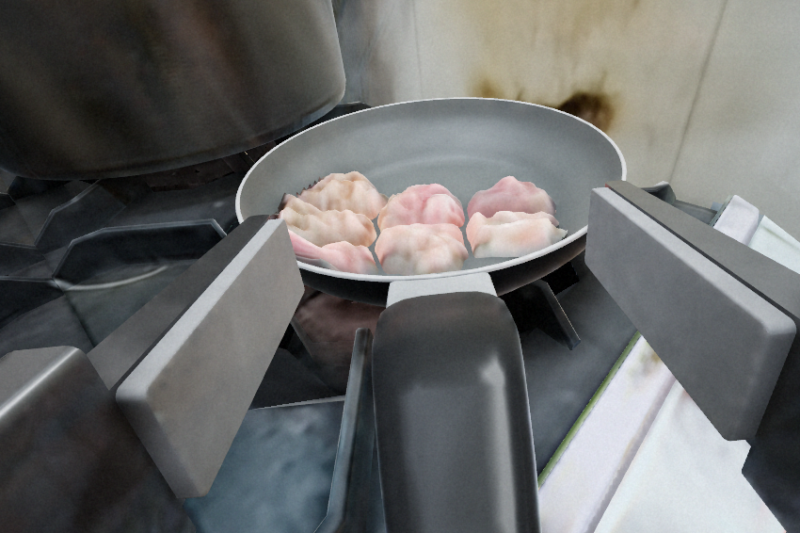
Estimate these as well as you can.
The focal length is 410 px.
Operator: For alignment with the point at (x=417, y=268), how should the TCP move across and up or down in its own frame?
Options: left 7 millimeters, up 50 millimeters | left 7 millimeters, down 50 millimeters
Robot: left 7 millimeters, down 50 millimeters
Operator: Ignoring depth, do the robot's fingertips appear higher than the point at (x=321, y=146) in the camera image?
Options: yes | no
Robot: no
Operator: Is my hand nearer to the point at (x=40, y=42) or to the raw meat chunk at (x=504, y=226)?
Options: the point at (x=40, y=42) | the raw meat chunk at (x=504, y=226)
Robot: the raw meat chunk at (x=504, y=226)
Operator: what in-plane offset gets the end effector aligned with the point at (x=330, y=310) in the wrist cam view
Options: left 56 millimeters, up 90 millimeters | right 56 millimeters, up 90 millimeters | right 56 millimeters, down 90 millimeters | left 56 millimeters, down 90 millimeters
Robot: left 56 millimeters, down 90 millimeters
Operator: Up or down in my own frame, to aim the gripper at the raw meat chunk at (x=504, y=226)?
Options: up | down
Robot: down
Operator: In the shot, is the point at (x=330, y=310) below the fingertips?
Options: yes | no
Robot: yes
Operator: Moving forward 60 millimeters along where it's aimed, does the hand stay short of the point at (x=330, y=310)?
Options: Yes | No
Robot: Yes
